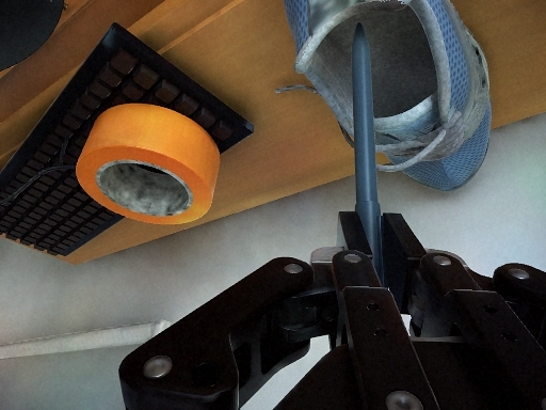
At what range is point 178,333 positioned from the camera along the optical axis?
91 millimetres

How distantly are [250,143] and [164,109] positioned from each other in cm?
10.1

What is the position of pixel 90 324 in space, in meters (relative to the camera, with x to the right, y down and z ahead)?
(-0.281, 0.183, 0.659)

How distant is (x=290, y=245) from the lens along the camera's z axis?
1.611 feet

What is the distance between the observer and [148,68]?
0.33 m

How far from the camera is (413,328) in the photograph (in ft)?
0.43

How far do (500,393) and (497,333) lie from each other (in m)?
0.01

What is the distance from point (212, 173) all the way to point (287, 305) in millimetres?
273

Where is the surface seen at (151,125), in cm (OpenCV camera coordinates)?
(-9.7, -6.4, 34.4)

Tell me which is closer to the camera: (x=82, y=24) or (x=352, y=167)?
(x=82, y=24)

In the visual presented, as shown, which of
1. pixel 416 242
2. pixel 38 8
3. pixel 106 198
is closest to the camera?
pixel 416 242

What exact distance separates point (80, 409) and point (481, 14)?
0.63 meters

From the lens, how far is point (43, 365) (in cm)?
67.2

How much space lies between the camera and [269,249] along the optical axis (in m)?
0.51

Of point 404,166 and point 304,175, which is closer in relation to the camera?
point 404,166

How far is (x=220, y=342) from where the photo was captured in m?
0.09

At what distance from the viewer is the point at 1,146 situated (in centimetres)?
46.2
